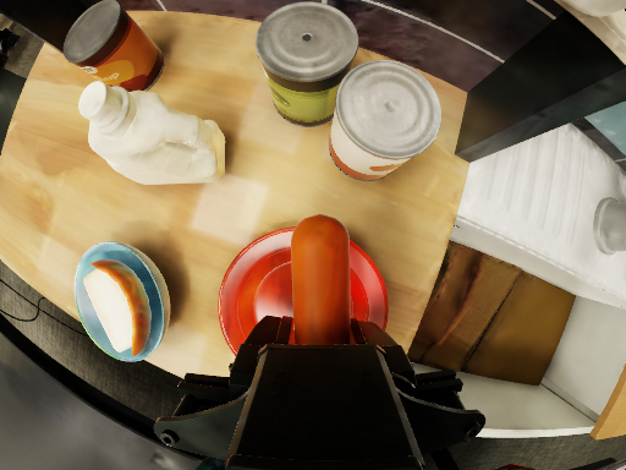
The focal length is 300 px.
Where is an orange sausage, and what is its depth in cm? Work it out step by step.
Pixel: (324, 323)
Opposite edges: (292, 280), (349, 279)
Size in pixels = √((349 - 292)² + (280 - 279)²) = 57 px
Real size ≈ 2.3 cm
Depth = focal length × real size / size in pixels = 300 × 2.3 / 57 = 12.1 cm
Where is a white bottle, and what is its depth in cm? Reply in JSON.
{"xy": [148, 145], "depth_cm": 9.9}
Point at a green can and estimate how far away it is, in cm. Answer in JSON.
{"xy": [287, 42], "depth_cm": 10.5}
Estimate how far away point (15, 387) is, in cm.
20.9
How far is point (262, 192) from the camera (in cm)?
16.7
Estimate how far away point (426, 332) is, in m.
0.31
